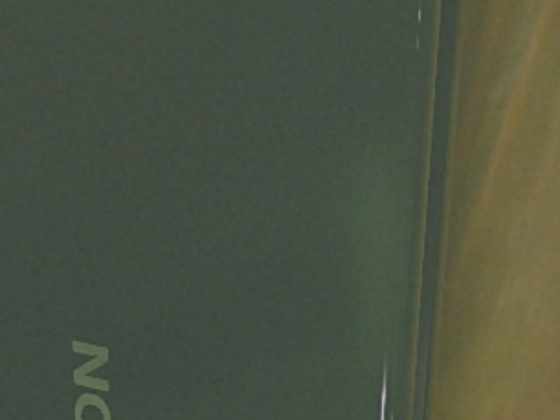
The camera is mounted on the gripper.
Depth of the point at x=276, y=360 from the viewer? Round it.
18 cm.

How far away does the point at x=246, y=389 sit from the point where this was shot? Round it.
19 cm.

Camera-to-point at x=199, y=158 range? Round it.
18 cm.

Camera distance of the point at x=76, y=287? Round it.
20 cm.

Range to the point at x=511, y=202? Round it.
19 cm.

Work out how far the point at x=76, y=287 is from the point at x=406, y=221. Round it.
7 cm.

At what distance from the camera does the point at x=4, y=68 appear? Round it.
19 cm.

